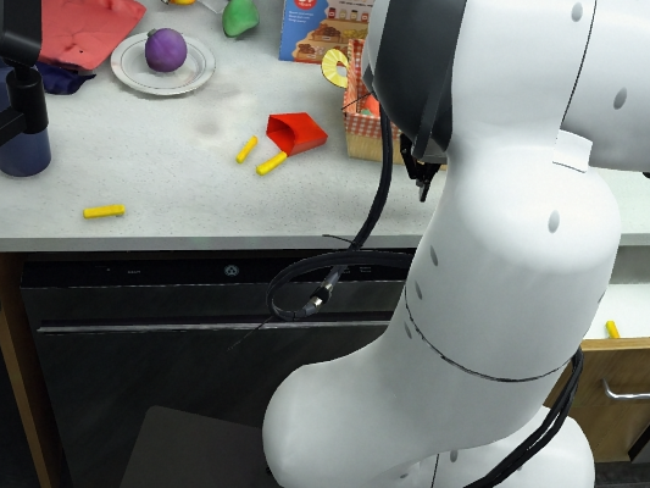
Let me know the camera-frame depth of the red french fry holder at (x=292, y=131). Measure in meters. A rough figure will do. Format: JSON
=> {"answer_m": 1.3}
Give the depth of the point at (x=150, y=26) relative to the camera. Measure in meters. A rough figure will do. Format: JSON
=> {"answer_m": 1.4}
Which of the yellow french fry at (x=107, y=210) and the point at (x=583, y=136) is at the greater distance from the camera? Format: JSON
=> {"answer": "yellow french fry at (x=107, y=210)"}
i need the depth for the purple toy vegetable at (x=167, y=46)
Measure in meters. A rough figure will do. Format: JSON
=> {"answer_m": 1.3}
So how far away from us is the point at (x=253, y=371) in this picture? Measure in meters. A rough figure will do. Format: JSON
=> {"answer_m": 1.3}
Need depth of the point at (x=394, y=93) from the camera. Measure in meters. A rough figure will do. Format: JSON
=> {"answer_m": 0.5}
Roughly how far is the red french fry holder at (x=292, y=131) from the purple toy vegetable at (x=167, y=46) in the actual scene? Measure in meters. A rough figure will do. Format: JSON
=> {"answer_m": 0.2}
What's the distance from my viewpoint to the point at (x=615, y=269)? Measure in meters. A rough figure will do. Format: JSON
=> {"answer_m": 1.4}
